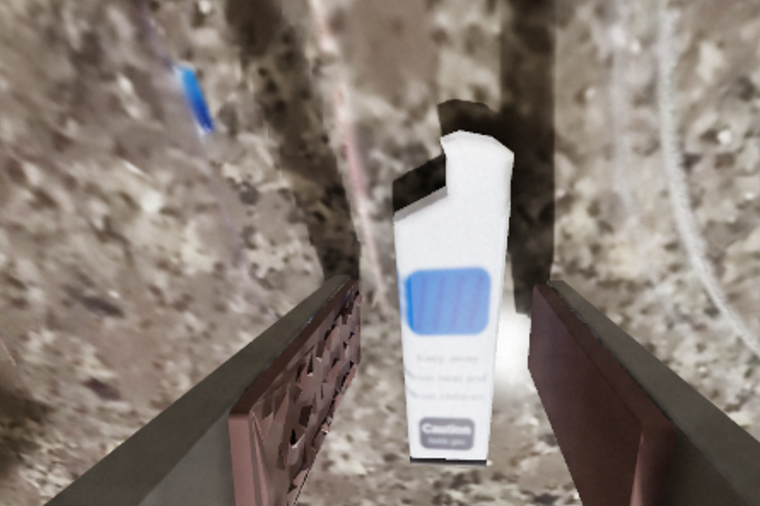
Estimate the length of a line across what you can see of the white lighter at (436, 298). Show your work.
Real span ≈ 2.2 cm
Edges: (397, 295), (500, 303)
Apparent span = √((500 - 397)² + (303 - 295)²) = 103 px
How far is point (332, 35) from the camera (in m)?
0.082
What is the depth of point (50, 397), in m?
0.124
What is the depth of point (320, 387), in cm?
6.5
